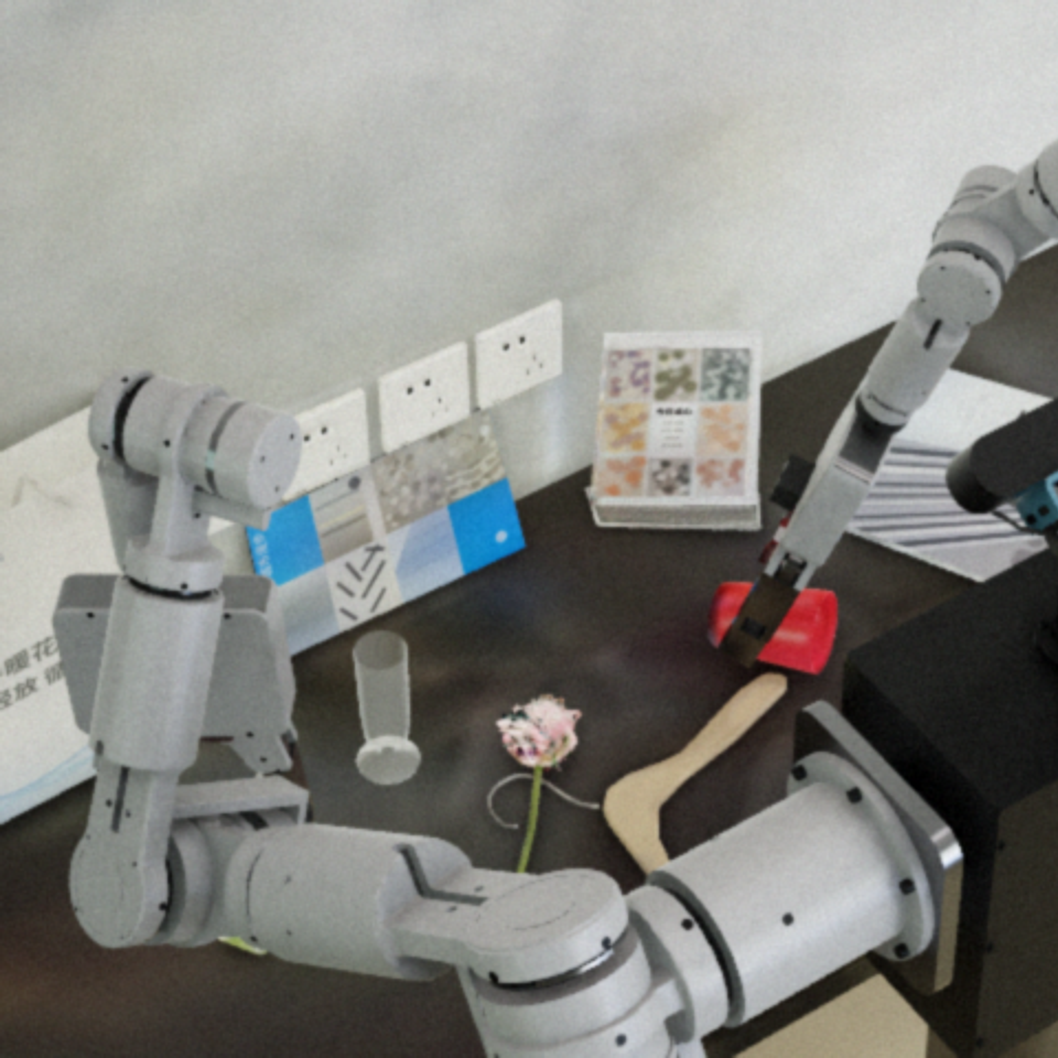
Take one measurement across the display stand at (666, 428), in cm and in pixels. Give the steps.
Actual size ~ 14.8 cm
Edge pixels: (595, 428), (760, 430)
Size in the image = sqrt((760 - 595)**2 + (430 - 428)**2) = 165 px
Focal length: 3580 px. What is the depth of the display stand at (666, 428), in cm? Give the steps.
Distance from the camera = focal length * actual size / size in the image = 3580 * 14.8 / 165 = 321.1 cm
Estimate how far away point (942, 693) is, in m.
2.35
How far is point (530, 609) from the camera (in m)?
3.20
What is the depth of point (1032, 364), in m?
3.45
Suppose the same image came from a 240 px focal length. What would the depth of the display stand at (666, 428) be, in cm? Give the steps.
Distance from the camera = focal length * actual size / size in the image = 240 * 14.8 / 165 = 21.5 cm
